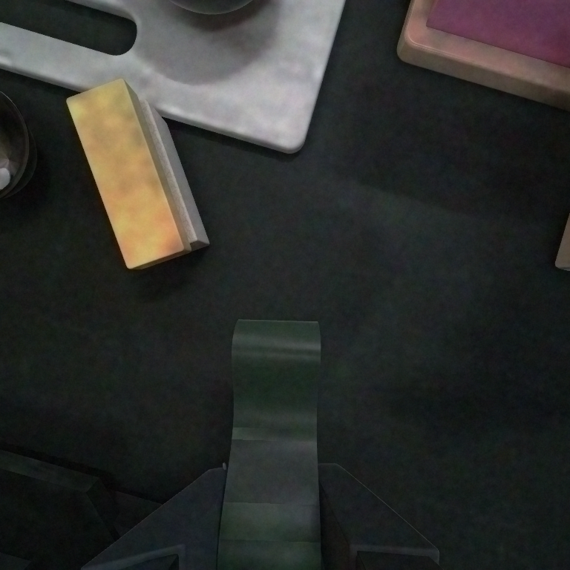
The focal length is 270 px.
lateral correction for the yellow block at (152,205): left
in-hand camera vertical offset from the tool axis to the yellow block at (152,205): 8.3cm up
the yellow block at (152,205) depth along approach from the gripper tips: 5.0cm
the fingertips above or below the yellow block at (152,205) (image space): below
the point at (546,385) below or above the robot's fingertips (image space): above
